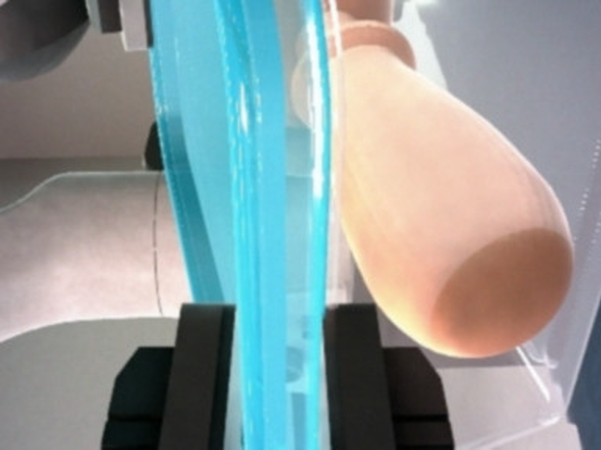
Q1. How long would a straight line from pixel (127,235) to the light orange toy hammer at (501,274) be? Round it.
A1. 0.51 metres

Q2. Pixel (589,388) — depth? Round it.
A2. 0.24 metres

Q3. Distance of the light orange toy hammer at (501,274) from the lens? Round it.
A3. 0.12 metres

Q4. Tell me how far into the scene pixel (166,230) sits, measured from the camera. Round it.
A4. 0.61 metres

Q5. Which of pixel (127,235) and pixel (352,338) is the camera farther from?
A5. pixel (127,235)

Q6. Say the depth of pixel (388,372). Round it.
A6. 0.10 metres

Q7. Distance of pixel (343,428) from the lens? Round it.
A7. 0.09 metres

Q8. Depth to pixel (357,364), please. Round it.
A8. 0.10 metres

